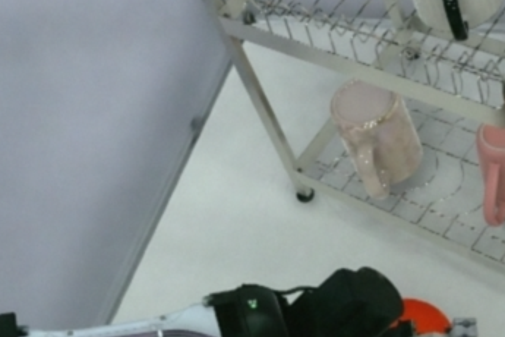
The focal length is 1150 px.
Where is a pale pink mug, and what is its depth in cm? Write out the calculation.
Location: (376, 138)
Endpoints: (345, 149), (410, 118)
Apparent size = sqrt((410 - 345)**2 + (149 - 118)**2) = 72 px
Real size ~ 8.6 cm
Distance from the camera = focal length * real size / apparent size = 1150 * 8.6 / 72 = 137.4 cm
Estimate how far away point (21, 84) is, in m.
1.475
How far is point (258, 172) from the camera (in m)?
1.607
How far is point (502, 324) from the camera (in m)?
1.308
